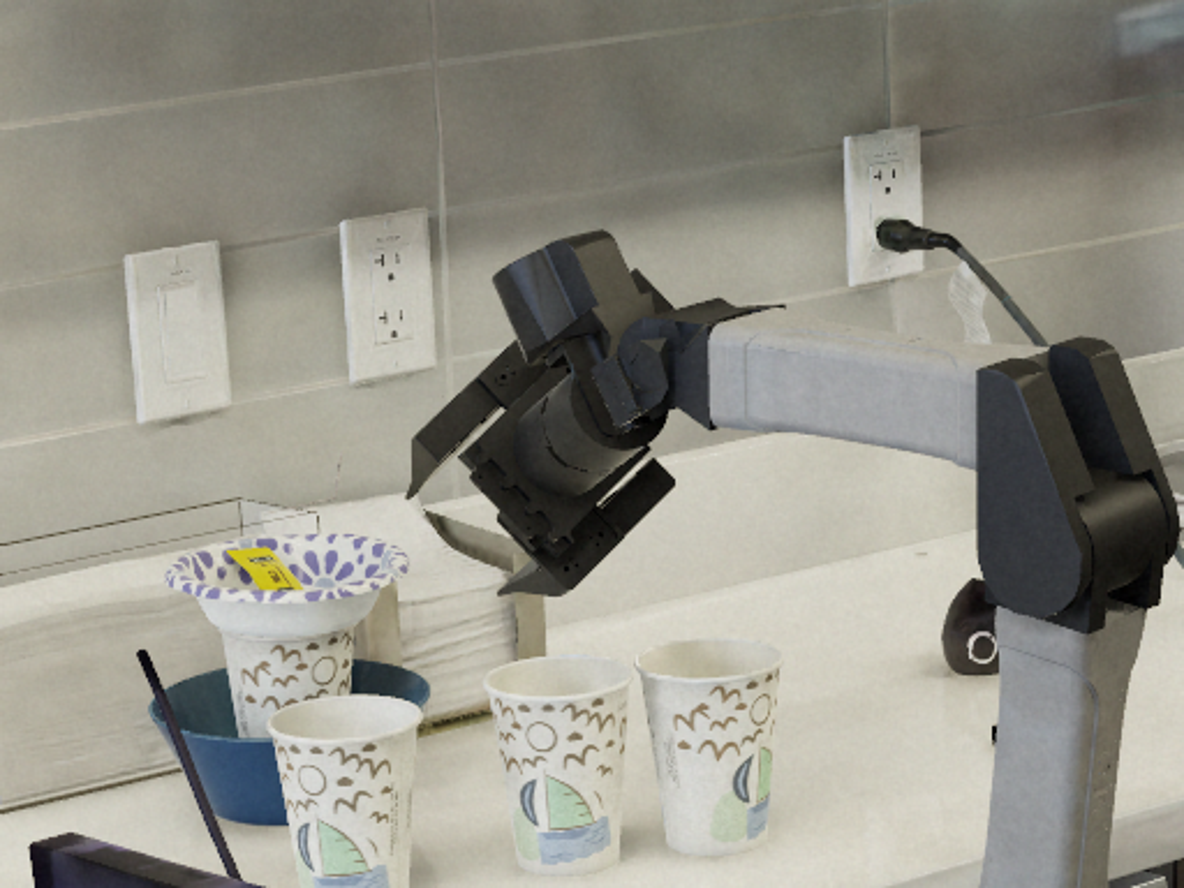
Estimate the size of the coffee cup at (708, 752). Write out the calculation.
True size: about 13.3 cm
Edge pixels: (708, 638), (708, 855)
Apparent size = 855 - 638 = 217 px
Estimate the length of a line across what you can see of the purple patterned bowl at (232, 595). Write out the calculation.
True size: about 13.1 cm
Edge pixels: (169, 586), (383, 586)
Apparent size = 383 - 169 = 214 px
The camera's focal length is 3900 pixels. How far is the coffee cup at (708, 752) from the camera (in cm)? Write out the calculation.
Distance from the camera = focal length * true size / apparent size = 3900 * 13.3 / 217 = 239.0 cm
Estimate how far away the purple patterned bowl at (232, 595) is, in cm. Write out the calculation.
Distance from the camera = focal length * true size / apparent size = 3900 * 13.1 / 214 = 238.7 cm
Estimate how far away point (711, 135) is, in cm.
284.3
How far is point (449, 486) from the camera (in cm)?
276.0
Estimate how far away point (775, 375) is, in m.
2.02
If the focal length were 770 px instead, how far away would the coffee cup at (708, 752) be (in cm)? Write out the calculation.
Distance from the camera = focal length * true size / apparent size = 770 * 13.3 / 217 = 47.2 cm
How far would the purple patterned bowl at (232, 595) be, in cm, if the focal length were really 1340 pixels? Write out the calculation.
Distance from the camera = focal length * true size / apparent size = 1340 * 13.1 / 214 = 82.0 cm
